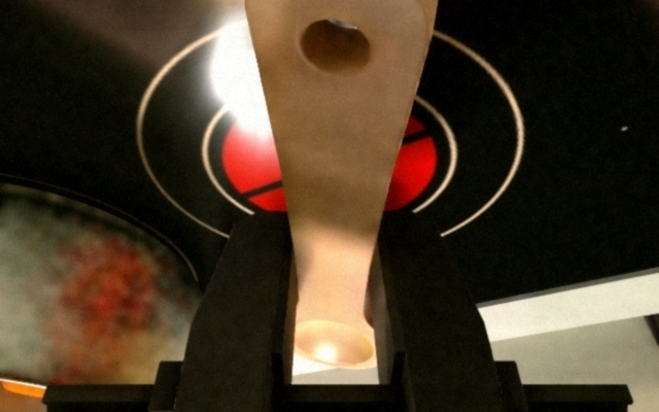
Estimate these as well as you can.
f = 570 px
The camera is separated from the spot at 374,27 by 57mm.
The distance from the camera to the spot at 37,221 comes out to 135mm.
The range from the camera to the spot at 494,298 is 197mm.
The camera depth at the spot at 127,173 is 142mm.
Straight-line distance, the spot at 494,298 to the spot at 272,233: 112mm.
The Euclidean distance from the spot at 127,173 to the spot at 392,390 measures 86mm.
